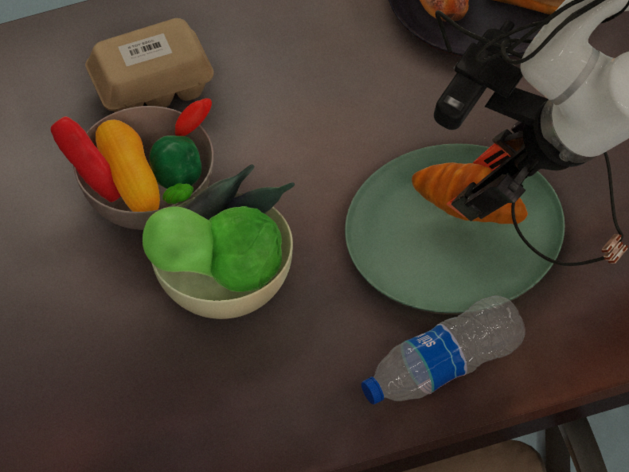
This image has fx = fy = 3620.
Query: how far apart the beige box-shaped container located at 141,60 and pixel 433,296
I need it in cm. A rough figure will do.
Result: 49 cm.
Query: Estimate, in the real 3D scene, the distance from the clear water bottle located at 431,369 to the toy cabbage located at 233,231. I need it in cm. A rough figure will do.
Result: 29 cm.
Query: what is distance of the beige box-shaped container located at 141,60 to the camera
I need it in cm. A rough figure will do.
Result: 445 cm.
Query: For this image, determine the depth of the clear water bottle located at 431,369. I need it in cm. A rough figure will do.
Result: 415 cm.
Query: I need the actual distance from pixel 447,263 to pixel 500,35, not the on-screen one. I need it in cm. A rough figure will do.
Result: 31 cm.
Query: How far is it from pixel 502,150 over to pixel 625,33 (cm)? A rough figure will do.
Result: 35 cm.
